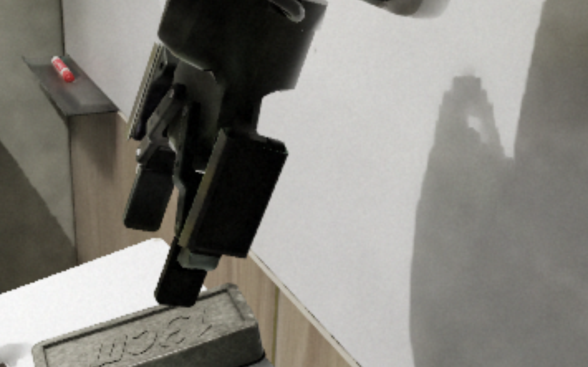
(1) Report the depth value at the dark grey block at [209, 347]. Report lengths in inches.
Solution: 18.5 in
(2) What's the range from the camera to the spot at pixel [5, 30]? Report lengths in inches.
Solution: 62.1 in
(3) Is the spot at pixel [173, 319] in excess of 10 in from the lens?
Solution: yes
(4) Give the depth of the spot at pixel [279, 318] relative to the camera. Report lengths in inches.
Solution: 35.4 in
